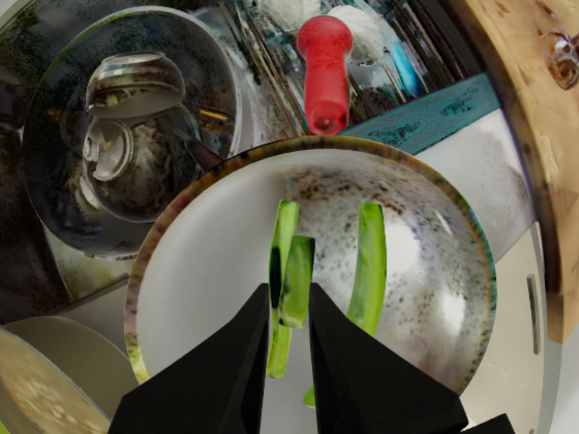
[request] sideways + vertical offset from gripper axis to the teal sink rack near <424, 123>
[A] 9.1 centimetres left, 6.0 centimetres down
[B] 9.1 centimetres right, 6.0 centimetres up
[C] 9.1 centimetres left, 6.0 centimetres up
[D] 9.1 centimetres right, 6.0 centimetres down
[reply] B
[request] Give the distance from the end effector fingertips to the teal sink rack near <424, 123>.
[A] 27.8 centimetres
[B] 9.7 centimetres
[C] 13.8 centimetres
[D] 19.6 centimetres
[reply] C
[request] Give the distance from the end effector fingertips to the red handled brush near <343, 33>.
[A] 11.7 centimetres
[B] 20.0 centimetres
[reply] B
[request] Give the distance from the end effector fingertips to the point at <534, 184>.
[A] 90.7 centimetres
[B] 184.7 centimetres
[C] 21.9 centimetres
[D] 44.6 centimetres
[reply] C
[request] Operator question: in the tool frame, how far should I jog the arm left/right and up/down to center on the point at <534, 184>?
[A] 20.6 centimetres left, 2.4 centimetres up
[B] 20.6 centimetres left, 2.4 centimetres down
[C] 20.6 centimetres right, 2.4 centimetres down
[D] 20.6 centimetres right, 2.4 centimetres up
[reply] D
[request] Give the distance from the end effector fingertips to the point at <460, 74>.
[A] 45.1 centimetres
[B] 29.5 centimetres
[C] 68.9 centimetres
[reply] B
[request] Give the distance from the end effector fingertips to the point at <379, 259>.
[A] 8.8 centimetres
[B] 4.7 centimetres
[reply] B
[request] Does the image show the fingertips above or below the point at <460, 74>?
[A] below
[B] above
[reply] A
